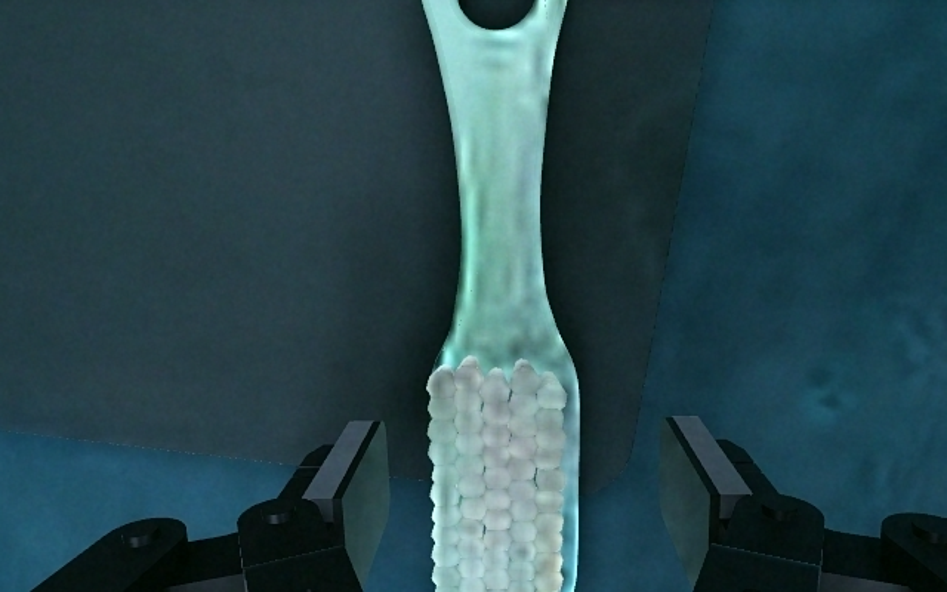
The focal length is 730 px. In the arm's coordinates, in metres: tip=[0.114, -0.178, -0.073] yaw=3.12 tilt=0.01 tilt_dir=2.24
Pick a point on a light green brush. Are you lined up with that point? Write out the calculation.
Light green brush: at (497, 466)
Where the gripper would land: (521, 451)
Offset right in the picture ~ -0.005 m
Offset up in the picture ~ -0.003 m
Picture right, in the arm's axes = (cos(yaw), sin(yaw)) = (cos(3.12), sin(3.12)) = (-1.000, 0.022)
Picture up, in the arm's axes = (-sin(yaw), cos(yaw)) = (-0.022, -1.000)
Move = offset right * picture right + offset up * picture up = -0.005 * (-1.000, 0.022) + (-0.003) * (-0.022, -1.000) = (0.005, 0.003) m
Target = tip + move = (0.114, -0.178) + (0.005, 0.003) = (0.119, -0.175) m
Distance to move = sqrt(0.005**2 + 0.003**2) = 0.006 m
Lined up (within 0.02 m)? 0.006 < 0.02, so yes
